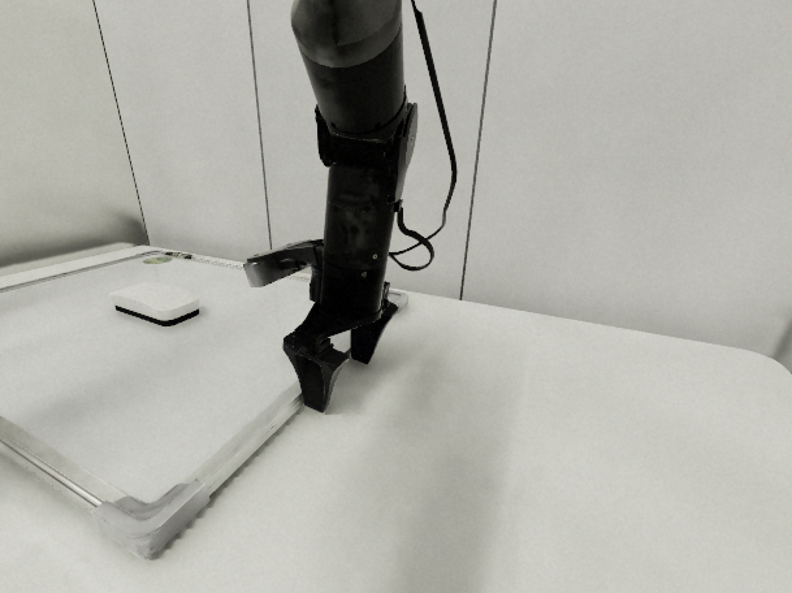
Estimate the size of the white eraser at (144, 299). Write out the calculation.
True size ~ 12.6 cm
Edge pixels: (111, 291), (198, 313)
Apparent size = sqrt((198 - 111)**2 + (313 - 291)**2) = 90 px
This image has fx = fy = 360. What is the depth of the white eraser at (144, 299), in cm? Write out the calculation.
Depth = focal length * true size / apparent size = 360 * 12.6 / 90 = 50.4 cm
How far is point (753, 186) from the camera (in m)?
0.41
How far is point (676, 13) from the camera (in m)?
0.39
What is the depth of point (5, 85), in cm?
64.3
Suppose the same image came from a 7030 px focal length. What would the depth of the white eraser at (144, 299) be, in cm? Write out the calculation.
Depth = focal length * true size / apparent size = 7030 * 12.6 / 90 = 984.2 cm
